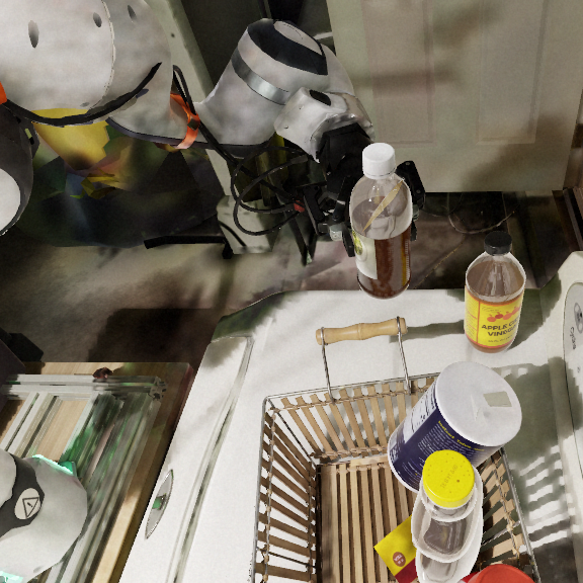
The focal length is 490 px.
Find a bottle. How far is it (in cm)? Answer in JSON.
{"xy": [385, 205], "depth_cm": 47.0}
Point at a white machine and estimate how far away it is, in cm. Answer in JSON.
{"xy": [209, 407], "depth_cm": 73.6}
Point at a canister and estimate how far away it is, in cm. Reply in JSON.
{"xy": [475, 409], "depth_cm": 44.0}
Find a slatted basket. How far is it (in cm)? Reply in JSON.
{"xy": [347, 539], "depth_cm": 54.1}
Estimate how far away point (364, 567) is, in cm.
52.3
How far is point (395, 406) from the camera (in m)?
0.646
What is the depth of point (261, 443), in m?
0.535
